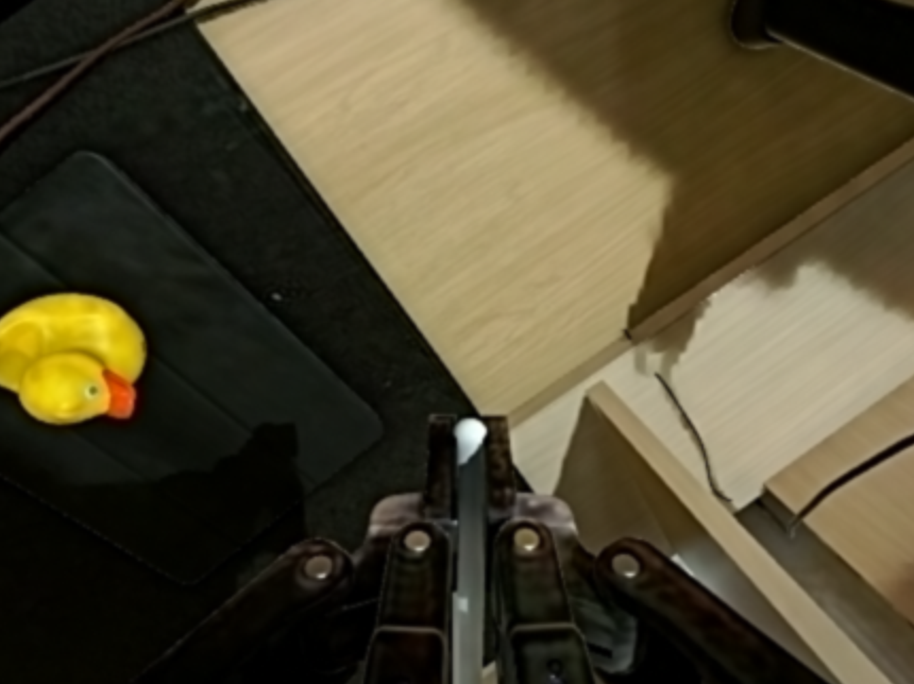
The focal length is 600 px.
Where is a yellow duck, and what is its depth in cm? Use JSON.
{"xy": [58, 364], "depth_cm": 28.2}
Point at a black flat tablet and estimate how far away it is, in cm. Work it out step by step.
Position in the image: (243, 381)
Edge pixels: (14, 484), (221, 267)
Size in the image = sqrt((221 - 14)^2 + (484 - 267)^2) = 300 px
Real size: about 17.9 cm
Depth = focal length * real size / size in the image = 600 * 17.9 / 300 = 35.8 cm
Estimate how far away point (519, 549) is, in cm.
11.5
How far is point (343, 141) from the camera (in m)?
0.35
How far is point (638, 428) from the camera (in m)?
0.41
